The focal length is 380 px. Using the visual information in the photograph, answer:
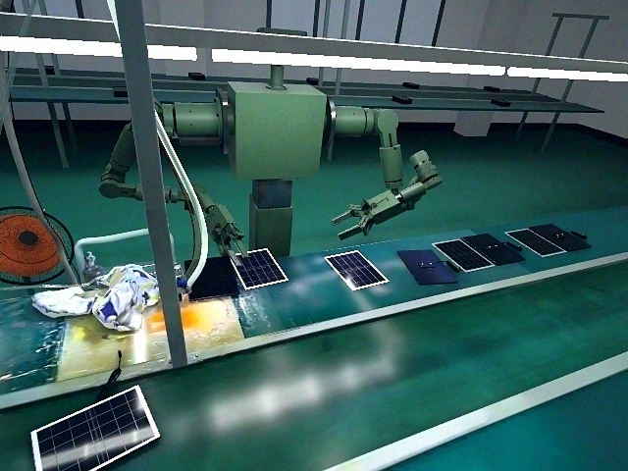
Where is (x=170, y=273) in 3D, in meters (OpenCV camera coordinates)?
(-0.296, 0.078, 0.788)

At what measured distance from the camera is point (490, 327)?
3.925 feet

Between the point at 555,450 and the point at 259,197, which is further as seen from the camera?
the point at 259,197

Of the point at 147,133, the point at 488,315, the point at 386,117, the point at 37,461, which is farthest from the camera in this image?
the point at 386,117

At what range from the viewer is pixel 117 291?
104.9cm

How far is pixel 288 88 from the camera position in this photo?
1283 millimetres

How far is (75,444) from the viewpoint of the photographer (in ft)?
2.49

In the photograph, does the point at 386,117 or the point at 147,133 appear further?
the point at 386,117

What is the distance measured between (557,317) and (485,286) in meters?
0.24

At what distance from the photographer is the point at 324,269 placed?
1.36 m

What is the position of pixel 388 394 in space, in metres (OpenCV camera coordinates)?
(0.183, 0.394, 0.946)

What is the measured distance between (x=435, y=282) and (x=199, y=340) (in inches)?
31.86

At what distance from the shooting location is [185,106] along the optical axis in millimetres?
1184

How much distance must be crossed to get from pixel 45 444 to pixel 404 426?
747 mm

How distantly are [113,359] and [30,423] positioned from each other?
0.638 feet

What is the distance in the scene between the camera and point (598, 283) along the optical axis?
147.3cm

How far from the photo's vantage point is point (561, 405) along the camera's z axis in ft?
3.14
